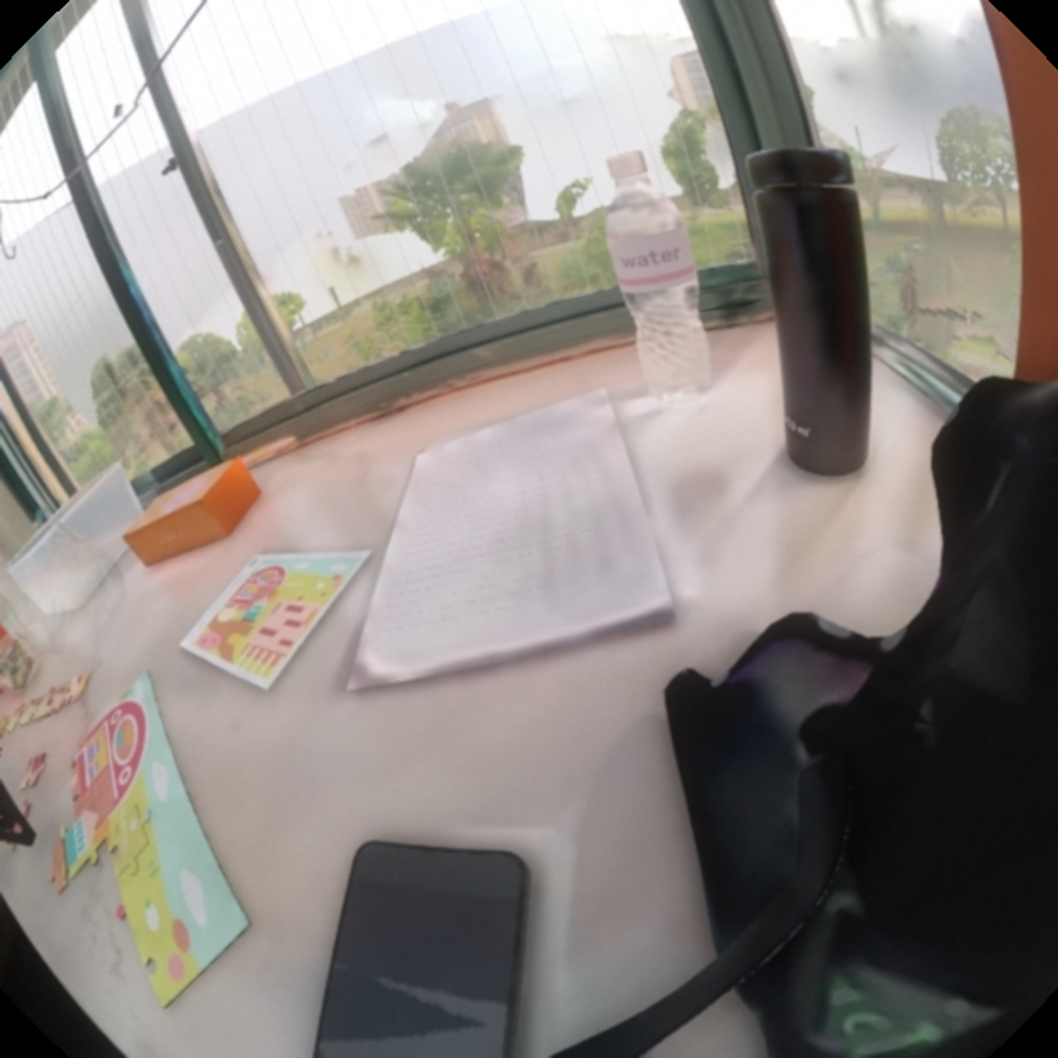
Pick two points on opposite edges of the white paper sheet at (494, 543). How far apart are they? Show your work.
Physical size ≈ 19.7 cm
Endpoints: (380, 575), (642, 502)
Size in the image = sqrt((642 - 380)^2 + (575 - 502)^2) = 272 px
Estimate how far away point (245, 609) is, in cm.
38.0
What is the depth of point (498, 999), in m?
0.113
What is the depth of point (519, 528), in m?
0.339
